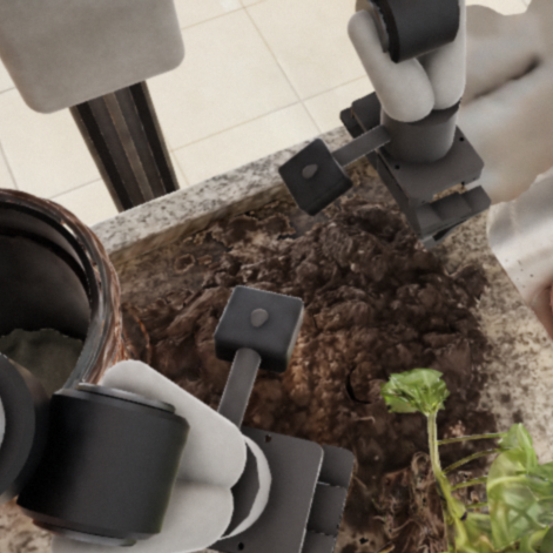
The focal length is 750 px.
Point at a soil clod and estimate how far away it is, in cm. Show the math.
Location: (426, 332)
Edge pixels: (419, 318), (446, 345)
Apparent span = √((446 − 419)² + (345 − 318)²) = 38 px
True span ≈ 3.4 cm
Distance from the camera = focal length × true span / apparent span = 750 × 3.4 / 38 = 67.1 cm
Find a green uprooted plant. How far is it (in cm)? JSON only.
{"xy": [520, 505], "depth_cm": 42.6}
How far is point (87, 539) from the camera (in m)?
0.285
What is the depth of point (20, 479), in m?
0.269
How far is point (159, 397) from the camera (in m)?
0.317
